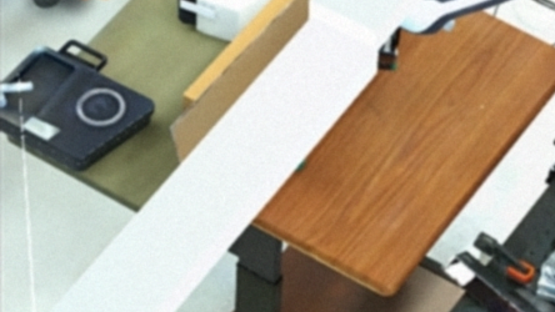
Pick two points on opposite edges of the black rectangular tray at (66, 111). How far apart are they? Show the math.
Physical size ≈ 17.9 cm
Edge pixels: (32, 148), (102, 74)
Apparent size = √((102 - 32)² + (148 - 74)²) = 102 px
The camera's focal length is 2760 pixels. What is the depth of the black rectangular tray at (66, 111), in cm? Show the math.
Distance from the camera = focal length · physical size / apparent size = 2760 · 17.9 / 102 = 484.4 cm
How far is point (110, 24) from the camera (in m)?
4.872
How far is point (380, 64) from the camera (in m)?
4.473
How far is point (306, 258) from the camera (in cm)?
525.6
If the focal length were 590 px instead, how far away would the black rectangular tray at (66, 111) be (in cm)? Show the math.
Distance from the camera = focal length · physical size / apparent size = 590 · 17.9 / 102 = 103.5 cm
